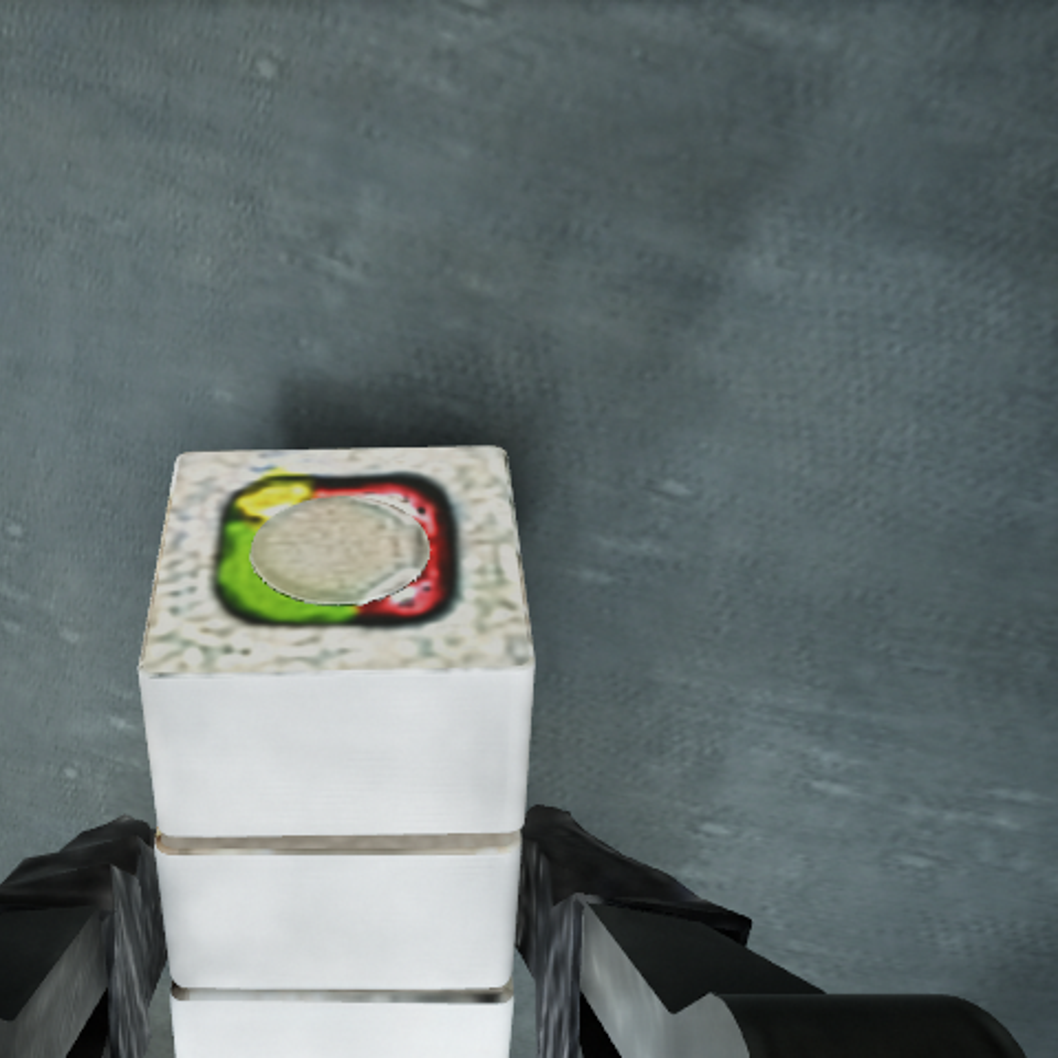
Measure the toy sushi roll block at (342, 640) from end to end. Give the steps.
True size ≈ 3.6 cm
Edge pixels: (143, 644), (531, 638)
Size in pixels = sqrt((531 - 143)^2 + (644 - 638)^2) = 388 px
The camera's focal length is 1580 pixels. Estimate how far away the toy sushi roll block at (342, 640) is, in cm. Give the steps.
Depth = focal length * true size / size in pixels = 1580 * 3.6 / 388 = 14.7 cm
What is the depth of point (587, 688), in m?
0.208
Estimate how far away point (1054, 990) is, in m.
0.237
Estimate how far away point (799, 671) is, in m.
0.204
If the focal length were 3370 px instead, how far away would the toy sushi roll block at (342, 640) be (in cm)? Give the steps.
Depth = focal length * true size / size in pixels = 3370 * 3.6 / 388 = 31.3 cm
